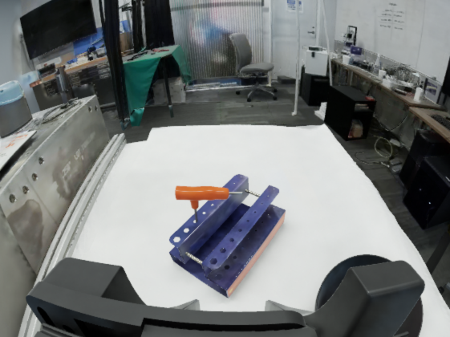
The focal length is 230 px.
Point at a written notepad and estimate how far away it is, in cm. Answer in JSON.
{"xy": [3, 148], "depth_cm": 33.9}
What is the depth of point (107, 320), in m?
0.032
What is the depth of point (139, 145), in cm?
71.4
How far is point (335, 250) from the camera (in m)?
0.388
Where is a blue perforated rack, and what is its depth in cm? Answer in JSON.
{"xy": [237, 229], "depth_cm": 34.2}
